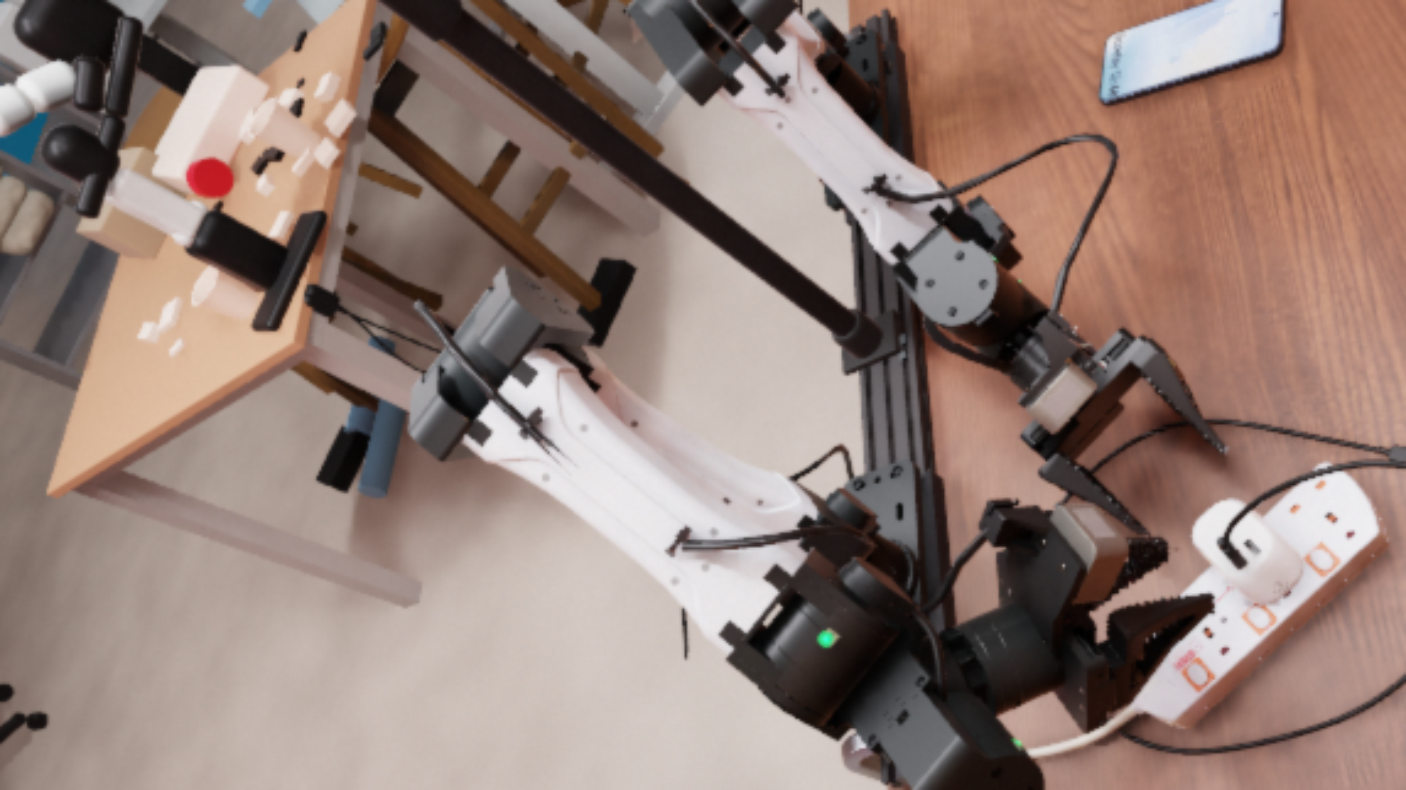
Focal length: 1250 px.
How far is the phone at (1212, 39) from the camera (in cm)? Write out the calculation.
Physical span ≈ 15.7 cm
Opposite edges: (1101, 76), (1285, 15)
Apparent span = √((1285 − 1101)² + (76 − 15)²) = 194 px
Distance from the camera = focal length × physical span / apparent span = 1250 × 15.7 / 194 = 101.2 cm
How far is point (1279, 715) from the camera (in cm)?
79.6
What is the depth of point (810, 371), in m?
2.34
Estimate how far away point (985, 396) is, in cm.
104.1
